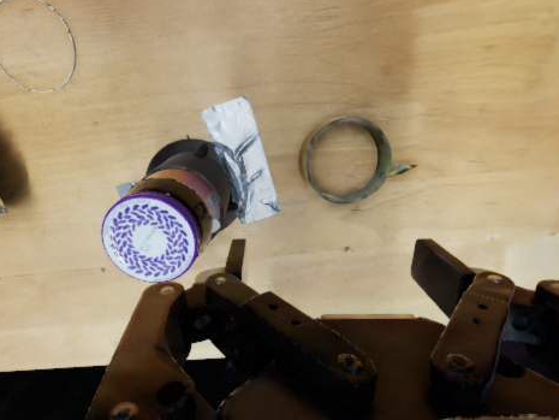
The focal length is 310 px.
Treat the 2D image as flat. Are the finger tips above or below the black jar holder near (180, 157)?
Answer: In the 2D image, the finger tips are below the black jar holder near (180, 157).
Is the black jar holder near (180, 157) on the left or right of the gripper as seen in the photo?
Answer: Left for the black jar holder near (180, 157).
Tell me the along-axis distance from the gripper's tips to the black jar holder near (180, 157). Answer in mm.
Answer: Still 138mm.
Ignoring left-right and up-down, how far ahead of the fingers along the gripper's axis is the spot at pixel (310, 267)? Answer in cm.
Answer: Roughly 16.8cm ahead of the tips.
